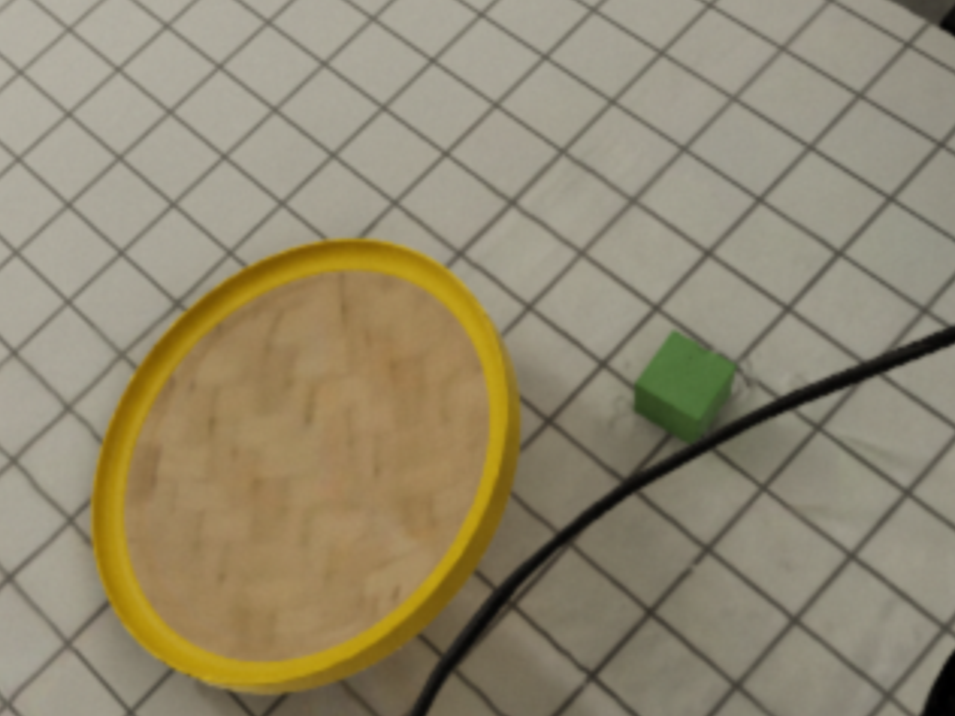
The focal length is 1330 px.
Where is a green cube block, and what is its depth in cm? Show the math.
Position in the image: (666, 394)
Edge pixels: (660, 425), (705, 350)
Span in the image = sqrt((705 - 660)^2 + (425 - 350)^2) = 87 px
Physical span: about 4.2 cm
Depth = focal length * physical span / span in the image = 1330 * 4.2 / 87 = 64.2 cm
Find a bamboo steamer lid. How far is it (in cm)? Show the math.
Position in the image: (349, 373)
Edge pixels: (136, 638), (475, 299)
Span in the image = sqrt((475 - 136)^2 + (638 - 299)^2) = 479 px
Physical span: about 21.8 cm
Depth = focal length * physical span / span in the image = 1330 * 21.8 / 479 = 60.5 cm
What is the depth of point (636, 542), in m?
0.608
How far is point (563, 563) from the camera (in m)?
0.610
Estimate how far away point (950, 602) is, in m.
0.573
